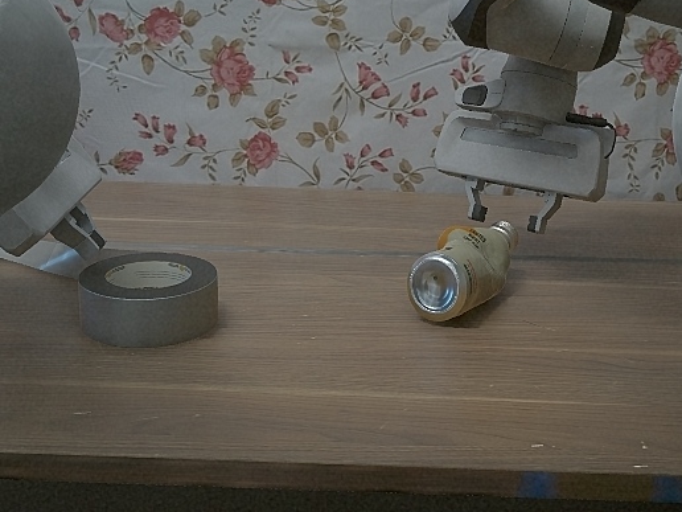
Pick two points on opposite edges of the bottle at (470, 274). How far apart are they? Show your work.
Actual size: about 8.6 cm
Endpoints: (437, 240), (492, 296)
Size in pixels = sqrt((492 - 437)^2 + (296 - 240)^2) = 78 px
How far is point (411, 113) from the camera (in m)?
1.486
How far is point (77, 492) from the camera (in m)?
2.275
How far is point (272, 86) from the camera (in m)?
1.466
